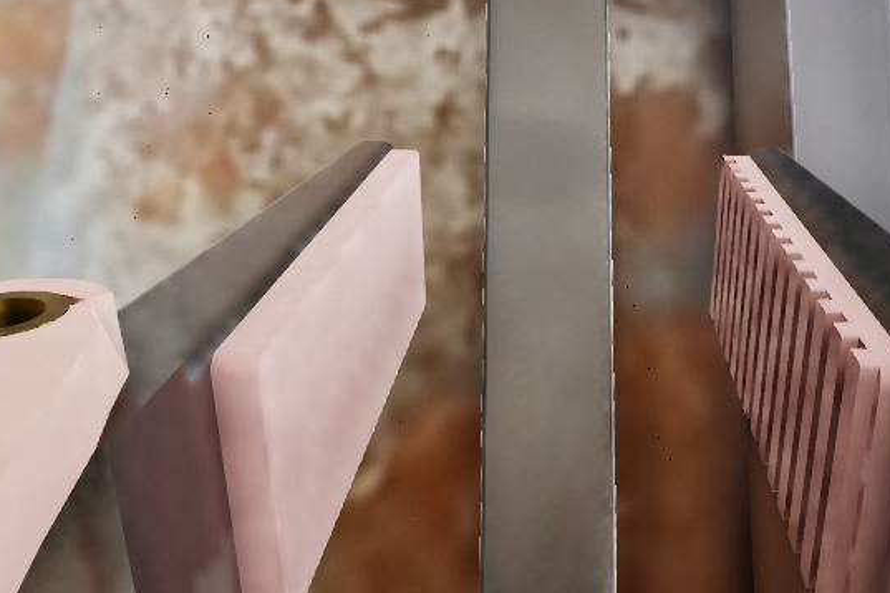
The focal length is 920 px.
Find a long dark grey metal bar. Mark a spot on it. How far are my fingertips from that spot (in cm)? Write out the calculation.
Where the fingertips would meet: pixel (568, 233), depth ≈ 10.8 cm
Long dark grey metal bar: pixel (541, 275), depth ≈ 13.1 cm
Ahead = object depth - fingertip depth = 13.1 - 10.8 = 2.3 cm
Right of the fingertips ≈ -0.4 cm
Down from the fingertips ≈ 0.4 cm
Straight-line distance = √(ahead² + right² + down²) = √(2.3² + (-0.4)² + 0.4²) = 2.4 cm
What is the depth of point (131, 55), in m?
0.177
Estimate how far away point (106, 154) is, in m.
0.173
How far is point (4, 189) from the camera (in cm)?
17.1
